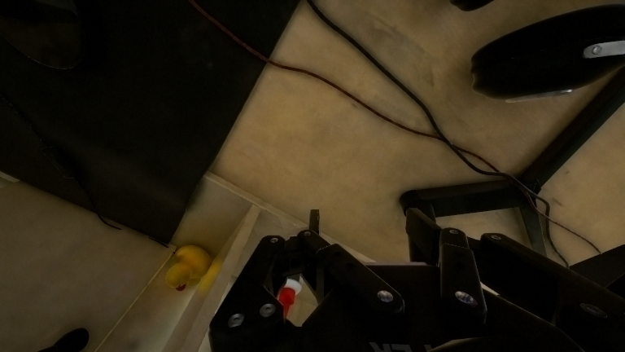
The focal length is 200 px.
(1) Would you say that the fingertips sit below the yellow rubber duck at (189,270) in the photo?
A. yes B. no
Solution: B.
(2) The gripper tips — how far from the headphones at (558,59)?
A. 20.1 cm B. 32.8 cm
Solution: A.
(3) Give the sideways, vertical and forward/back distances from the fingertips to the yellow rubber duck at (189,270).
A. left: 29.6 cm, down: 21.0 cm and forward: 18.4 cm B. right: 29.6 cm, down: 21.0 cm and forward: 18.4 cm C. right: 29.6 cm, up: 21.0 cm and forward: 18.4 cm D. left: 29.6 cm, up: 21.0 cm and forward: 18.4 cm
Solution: A.
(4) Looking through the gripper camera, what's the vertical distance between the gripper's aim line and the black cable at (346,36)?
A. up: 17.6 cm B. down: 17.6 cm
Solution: A.
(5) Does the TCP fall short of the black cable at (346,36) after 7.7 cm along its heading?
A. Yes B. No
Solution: A.
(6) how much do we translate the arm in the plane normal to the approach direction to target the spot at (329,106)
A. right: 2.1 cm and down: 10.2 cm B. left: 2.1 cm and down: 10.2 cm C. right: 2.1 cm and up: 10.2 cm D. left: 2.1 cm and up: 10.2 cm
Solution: D.
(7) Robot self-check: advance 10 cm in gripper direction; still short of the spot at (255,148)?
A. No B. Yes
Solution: B.
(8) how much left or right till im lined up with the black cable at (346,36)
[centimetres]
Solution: left: 0.4 cm
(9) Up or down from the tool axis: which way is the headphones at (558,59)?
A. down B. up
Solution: B.
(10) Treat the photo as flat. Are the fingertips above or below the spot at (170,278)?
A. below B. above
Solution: B.
